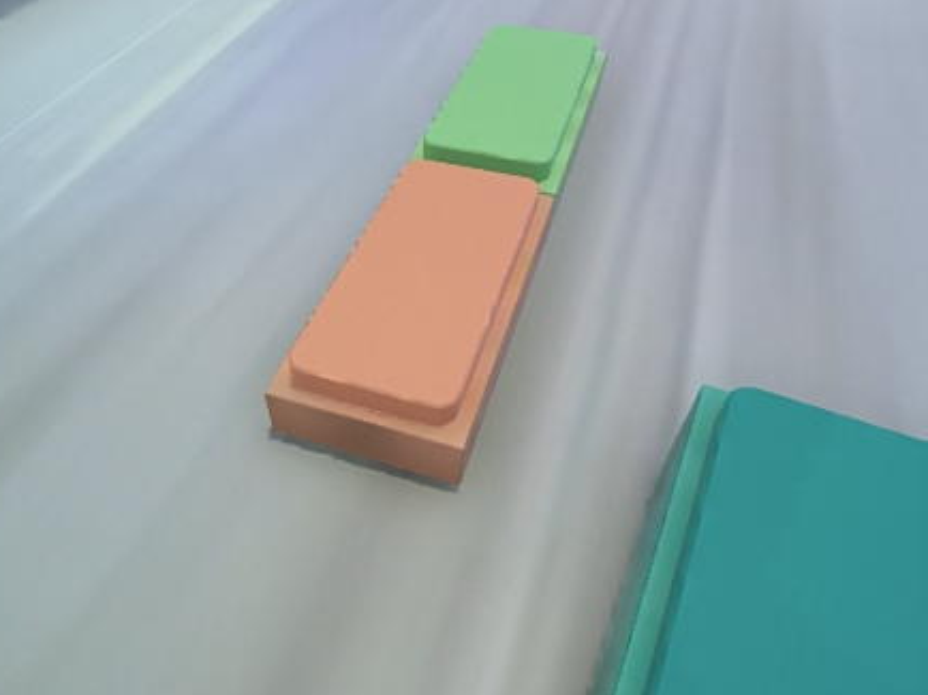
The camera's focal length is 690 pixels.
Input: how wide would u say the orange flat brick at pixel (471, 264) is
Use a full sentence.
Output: The physical width of the orange flat brick at pixel (471, 264) comes out to 1.2 in.
